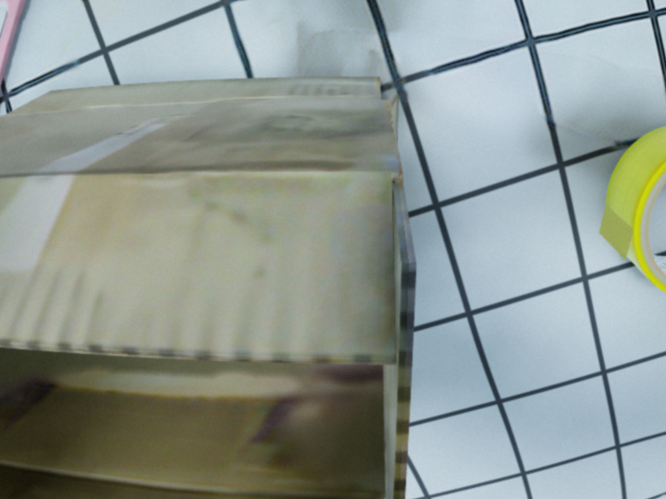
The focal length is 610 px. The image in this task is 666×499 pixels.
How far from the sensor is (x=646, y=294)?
0.356 meters

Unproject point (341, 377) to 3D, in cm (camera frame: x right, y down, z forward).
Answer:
(0.3, 5.2, 24.6)

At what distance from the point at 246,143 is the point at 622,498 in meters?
0.421

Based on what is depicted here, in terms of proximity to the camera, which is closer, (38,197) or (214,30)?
(38,197)

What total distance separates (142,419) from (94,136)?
0.348ft

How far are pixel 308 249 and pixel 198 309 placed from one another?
0.088 ft

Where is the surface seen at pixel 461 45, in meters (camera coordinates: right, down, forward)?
(0.068, -0.110, 0.311)

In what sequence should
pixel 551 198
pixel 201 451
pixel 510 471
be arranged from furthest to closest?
1. pixel 510 471
2. pixel 551 198
3. pixel 201 451

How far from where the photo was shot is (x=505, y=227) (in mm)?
346

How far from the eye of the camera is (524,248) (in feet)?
1.149

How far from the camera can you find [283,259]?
5.05 inches

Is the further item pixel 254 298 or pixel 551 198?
pixel 551 198

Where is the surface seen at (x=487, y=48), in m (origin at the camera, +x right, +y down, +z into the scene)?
(0.082, -0.109, 0.310)

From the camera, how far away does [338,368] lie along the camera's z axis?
25.3cm

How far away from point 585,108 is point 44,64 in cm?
31.7

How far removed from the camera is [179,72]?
1.069 ft

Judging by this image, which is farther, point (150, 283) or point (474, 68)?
point (474, 68)

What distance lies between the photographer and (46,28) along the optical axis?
31.9 centimetres

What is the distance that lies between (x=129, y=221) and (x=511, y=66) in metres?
0.245

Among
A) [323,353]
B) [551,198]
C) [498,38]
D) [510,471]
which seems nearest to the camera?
[323,353]

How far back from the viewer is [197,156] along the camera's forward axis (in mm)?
165

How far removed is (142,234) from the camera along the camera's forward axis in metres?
0.135

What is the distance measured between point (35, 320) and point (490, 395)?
1.077 feet
